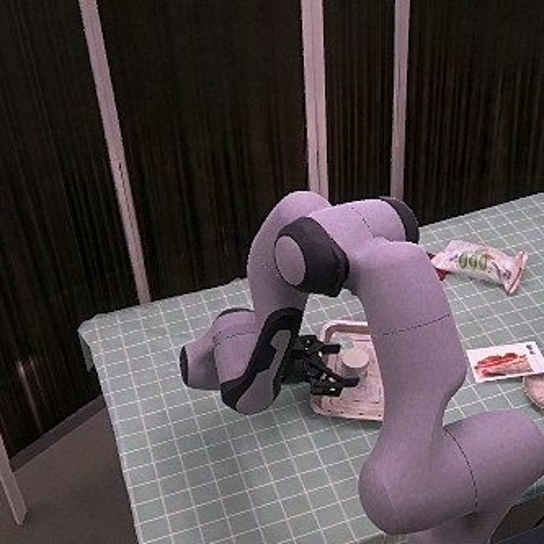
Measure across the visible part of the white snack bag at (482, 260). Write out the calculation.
True span ≈ 17.8 cm
Endpoints: (446, 248), (520, 273)
Span in the image = √((520 - 446)² + (273 - 248)²) = 78 px
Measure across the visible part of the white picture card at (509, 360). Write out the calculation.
True span ≈ 14.1 cm
Endpoints: (470, 366), (542, 356)
Span in the image = √((542 - 470)² + (366 - 356)²) = 73 px
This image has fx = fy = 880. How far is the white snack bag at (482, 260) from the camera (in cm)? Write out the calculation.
Depth = focal length · true span / span in the image = 880 · 17.8 / 78 = 200.8 cm
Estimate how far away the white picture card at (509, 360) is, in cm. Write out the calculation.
Depth = focal length · true span / span in the image = 880 · 14.1 / 73 = 170.0 cm
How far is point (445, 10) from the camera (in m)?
2.27
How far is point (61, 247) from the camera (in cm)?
211.5
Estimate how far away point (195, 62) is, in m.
1.98
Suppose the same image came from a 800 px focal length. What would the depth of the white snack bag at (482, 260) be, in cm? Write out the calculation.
Depth = focal length · true span / span in the image = 800 · 17.8 / 78 = 182.6 cm
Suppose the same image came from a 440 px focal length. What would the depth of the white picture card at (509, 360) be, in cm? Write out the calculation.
Depth = focal length · true span / span in the image = 440 · 14.1 / 73 = 85.0 cm
